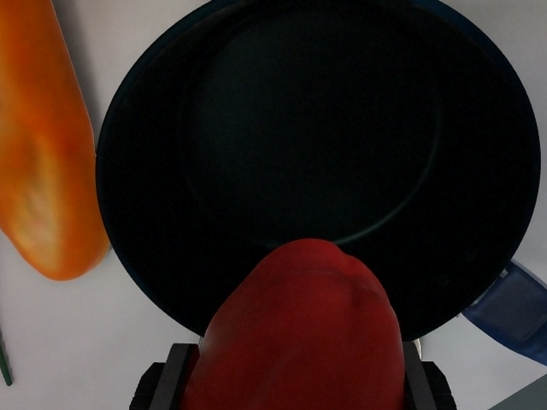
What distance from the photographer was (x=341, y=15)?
20.4 centimetres

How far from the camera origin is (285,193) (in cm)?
25.5

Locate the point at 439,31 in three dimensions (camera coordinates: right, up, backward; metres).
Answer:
(0.064, 0.066, -0.159)

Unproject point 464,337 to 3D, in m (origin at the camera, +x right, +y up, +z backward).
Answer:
(0.146, -0.102, -0.318)

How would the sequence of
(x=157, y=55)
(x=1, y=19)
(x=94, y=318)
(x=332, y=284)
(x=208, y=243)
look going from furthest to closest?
(x=94, y=318), (x=208, y=243), (x=1, y=19), (x=157, y=55), (x=332, y=284)

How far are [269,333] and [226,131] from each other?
0.519 ft

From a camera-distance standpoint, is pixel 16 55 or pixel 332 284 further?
pixel 16 55

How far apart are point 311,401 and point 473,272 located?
12.7 cm

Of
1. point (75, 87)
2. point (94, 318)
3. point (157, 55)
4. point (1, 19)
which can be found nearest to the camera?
point (157, 55)

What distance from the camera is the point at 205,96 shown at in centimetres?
22.6

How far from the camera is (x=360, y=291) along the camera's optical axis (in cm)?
10.4

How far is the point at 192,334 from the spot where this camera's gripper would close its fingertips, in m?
0.211

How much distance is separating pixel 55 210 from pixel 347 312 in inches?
7.58

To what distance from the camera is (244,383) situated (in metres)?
0.099

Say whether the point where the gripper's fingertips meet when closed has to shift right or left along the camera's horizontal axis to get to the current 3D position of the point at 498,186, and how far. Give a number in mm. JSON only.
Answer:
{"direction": "right", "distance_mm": 94}

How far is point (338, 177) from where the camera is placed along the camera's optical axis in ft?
0.814

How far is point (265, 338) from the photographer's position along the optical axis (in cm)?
9.7

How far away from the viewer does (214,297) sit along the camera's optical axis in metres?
0.223

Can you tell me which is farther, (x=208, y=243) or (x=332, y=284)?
(x=208, y=243)

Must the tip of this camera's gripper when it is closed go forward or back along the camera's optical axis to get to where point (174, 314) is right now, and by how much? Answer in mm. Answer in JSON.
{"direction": "forward", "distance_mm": 68}

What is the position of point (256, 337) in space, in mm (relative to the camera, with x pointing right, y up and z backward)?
(-4, -31, -98)

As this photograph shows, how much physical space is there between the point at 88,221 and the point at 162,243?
67mm

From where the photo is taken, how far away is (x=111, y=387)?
35.8cm

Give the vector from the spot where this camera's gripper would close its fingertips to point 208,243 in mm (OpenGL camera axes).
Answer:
(-43, 27, -117)

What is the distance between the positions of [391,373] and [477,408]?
1.082 ft

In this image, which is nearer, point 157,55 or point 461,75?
point 157,55

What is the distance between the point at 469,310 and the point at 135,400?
0.160m
